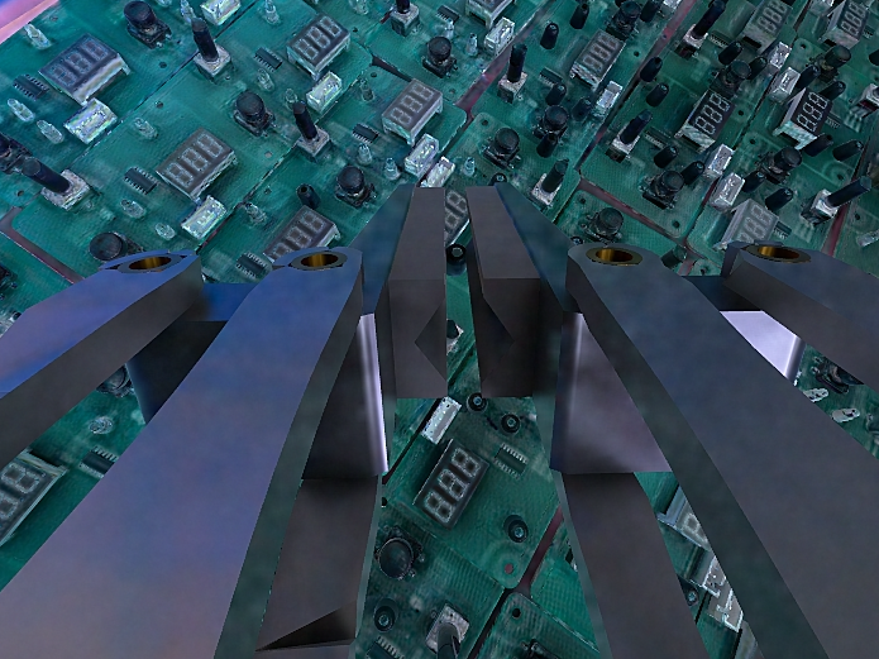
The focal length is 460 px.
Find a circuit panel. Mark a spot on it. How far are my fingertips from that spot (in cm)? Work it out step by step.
Where the fingertips would meet: pixel (455, 224), depth ≈ 11.8 cm
Circuit panel: pixel (152, 168), depth ≈ 16.9 cm
Ahead = object depth − fingertip depth = 16.9 − 11.8 = 5.1 cm
Right of the fingertips ≈ -11.3 cm
Down from the fingertips ≈ -2.7 cm
Total distance = √(ahead² + right² + down²) = √(5.1² + (-11.3)² + (-2.7)²) = 12.7 cm
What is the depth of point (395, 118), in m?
0.178
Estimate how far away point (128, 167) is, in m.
0.167
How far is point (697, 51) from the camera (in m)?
0.218
